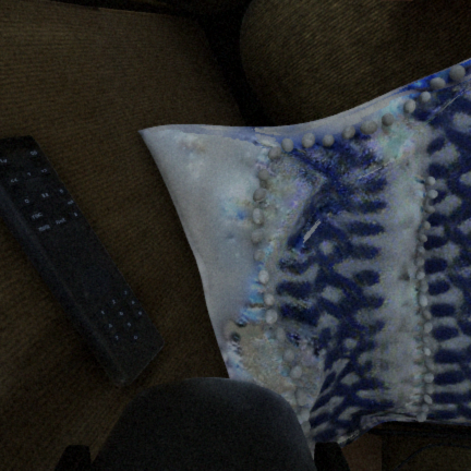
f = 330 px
The black remote control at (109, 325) is located 12.0 centimetres from the end effector's fingertips.
The side of the gripper that the thin black cable at (419, 426) is on is the right.
Counting only the direction the gripper points, the thin black cable at (419, 426) is ahead of the jaw tips by 19.5 centimetres.
